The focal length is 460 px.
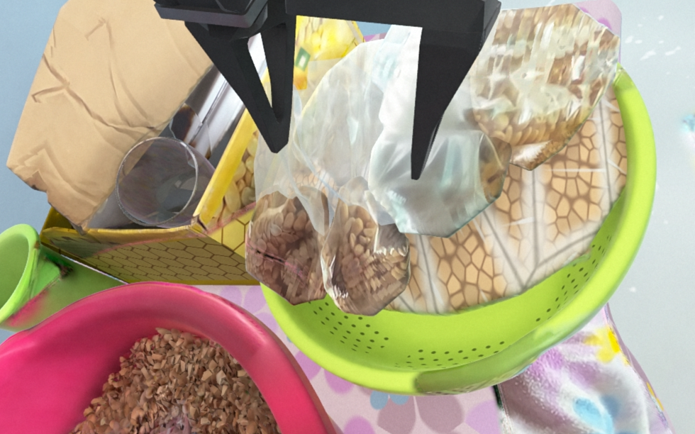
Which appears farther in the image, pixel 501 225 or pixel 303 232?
pixel 303 232

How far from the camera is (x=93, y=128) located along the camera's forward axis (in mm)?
416

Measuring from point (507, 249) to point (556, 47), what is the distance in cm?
14.5

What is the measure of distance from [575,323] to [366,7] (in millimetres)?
222

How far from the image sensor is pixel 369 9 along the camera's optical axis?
0.507 ft

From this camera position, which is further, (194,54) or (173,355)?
(194,54)

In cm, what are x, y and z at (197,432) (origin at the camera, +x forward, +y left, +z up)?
(34.2, 11.1, -16.0)

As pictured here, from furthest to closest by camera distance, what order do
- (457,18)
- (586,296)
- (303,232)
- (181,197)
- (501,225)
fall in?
(181,197), (303,232), (501,225), (586,296), (457,18)

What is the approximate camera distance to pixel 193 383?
34.8 centimetres

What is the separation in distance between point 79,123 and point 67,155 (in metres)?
0.031

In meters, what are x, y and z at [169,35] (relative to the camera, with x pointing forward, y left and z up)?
(0.447, 0.174, 0.177)

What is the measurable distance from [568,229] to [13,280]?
0.611m

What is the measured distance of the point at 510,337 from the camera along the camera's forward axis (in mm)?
370

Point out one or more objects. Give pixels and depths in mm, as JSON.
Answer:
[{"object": "clear drinking glass", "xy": [157, 168], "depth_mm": 466}]

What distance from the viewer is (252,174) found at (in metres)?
0.464

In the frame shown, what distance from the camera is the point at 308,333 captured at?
1.173ft

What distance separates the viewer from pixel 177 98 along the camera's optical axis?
0.448 metres

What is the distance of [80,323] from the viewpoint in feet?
1.201
